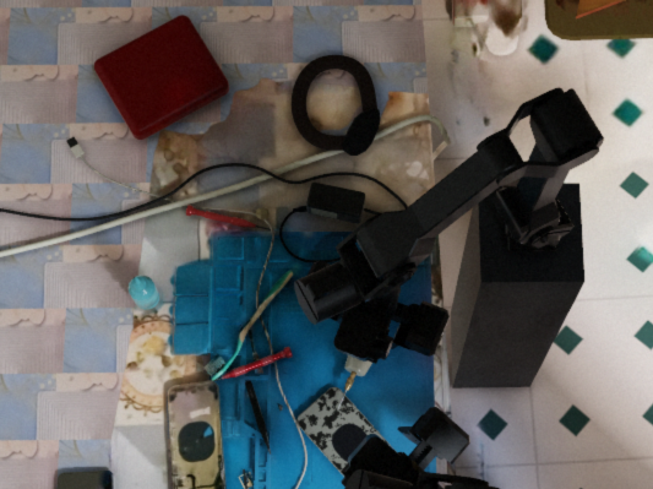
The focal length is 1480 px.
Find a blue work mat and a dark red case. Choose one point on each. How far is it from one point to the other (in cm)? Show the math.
Blue work mat: at (235, 291), depth ≈ 197.4 cm
Dark red case: at (140, 85), depth ≈ 202.2 cm
Offset across the image ≈ 31.1 cm
Depth offset = 202.2 - 197.4 = 4.8 cm
Straight-line distance = √(offset across the image² + depth offset²) = √(31.1² + 4.8²) = 31.5 cm
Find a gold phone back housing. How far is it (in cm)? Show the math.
Position in the image: (189, 400)
Edges: (170, 438), (222, 434)
Size in the image = √((222 - 170)² + (438 - 434)²) = 52 px
Physical size ≈ 6.9 cm
Distance = focal length · physical size / size in the image = 1480 · 6.9 / 52 = 196.4 cm
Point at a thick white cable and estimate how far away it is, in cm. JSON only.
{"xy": [265, 175], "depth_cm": 201.5}
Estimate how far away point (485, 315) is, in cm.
216.2
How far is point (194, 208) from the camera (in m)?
1.998
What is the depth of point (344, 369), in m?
1.946
